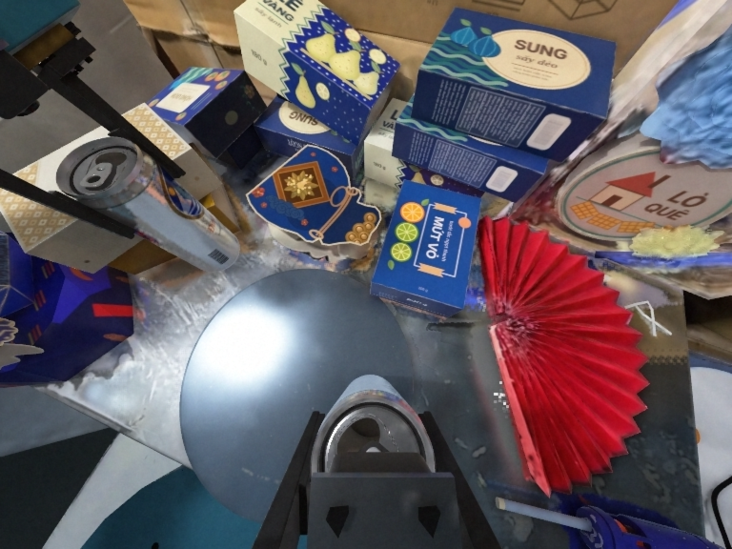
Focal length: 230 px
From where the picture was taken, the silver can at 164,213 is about 17.4 cm away.
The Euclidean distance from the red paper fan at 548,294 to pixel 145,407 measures 46.5 cm.
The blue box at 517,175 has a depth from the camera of 22.6 cm.
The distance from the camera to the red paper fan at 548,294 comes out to 27.1 cm.
